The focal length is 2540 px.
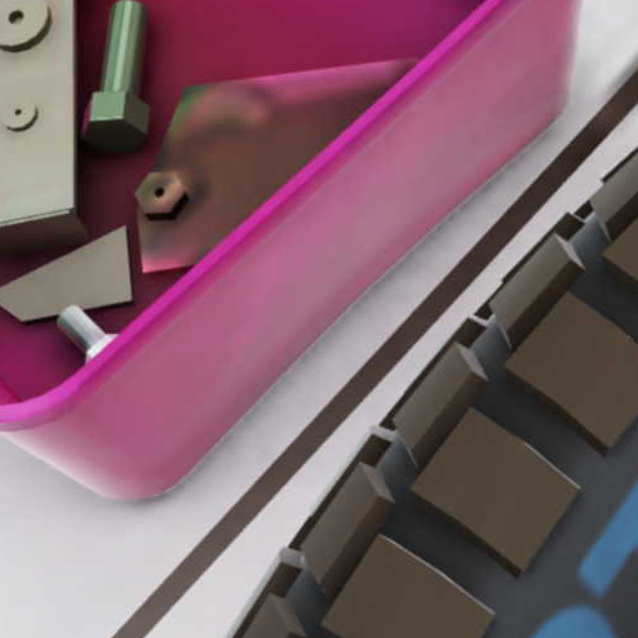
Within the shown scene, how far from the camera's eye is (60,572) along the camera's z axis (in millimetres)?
453

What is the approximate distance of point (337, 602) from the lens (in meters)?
0.238

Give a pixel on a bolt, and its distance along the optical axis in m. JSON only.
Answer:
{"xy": [121, 104], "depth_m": 0.478}

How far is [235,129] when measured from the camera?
480 millimetres

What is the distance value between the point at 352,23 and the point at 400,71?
0.017 metres

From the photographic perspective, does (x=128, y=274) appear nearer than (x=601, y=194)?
No

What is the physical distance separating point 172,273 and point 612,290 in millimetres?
226

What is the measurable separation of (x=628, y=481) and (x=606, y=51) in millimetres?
244

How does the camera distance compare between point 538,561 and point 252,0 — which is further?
point 252,0

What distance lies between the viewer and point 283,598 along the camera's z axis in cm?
24.8

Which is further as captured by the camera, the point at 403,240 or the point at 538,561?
the point at 403,240

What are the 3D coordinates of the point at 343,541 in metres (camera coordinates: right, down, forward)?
(0.002, 0.021, 0.243)

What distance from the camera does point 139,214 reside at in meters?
0.477

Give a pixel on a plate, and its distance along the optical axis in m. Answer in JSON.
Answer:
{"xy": [61, 288], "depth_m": 0.474}

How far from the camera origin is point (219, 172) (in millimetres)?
477

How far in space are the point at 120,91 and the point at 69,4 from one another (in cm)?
2.4

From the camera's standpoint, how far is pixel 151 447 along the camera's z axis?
0.430 meters

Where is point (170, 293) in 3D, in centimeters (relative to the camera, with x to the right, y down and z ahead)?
(-2.3, -0.4, 39.4)

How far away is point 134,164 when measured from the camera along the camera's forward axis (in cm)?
48.5
